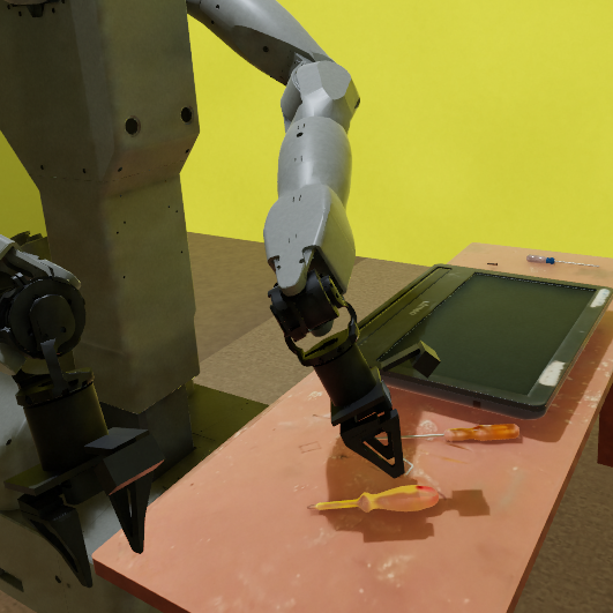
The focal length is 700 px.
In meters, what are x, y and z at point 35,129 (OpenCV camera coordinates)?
(-0.439, -0.286, 1.124)

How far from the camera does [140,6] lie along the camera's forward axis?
101.2 centimetres

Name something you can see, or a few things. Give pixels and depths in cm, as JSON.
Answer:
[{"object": "yellow screwdriver", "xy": [419, 499], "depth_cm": 84.4}]

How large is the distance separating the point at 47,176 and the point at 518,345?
0.807 m

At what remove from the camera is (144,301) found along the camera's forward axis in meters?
1.217

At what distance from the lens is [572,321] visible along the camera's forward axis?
3.868 ft

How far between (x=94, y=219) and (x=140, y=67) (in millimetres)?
253

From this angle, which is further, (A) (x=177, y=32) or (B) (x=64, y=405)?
(A) (x=177, y=32)

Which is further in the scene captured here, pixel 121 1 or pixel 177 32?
pixel 177 32

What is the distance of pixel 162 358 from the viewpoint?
1.278 metres

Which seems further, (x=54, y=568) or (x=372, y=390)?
(x=54, y=568)

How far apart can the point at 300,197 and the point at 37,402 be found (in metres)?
0.415

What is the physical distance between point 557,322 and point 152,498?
761mm

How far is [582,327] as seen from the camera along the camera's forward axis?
3.757 ft

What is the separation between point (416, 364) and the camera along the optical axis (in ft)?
2.641

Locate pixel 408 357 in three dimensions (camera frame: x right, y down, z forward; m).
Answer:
(0.116, 0.057, 0.815)

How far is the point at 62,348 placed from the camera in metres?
0.584

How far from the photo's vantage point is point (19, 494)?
4.235 ft
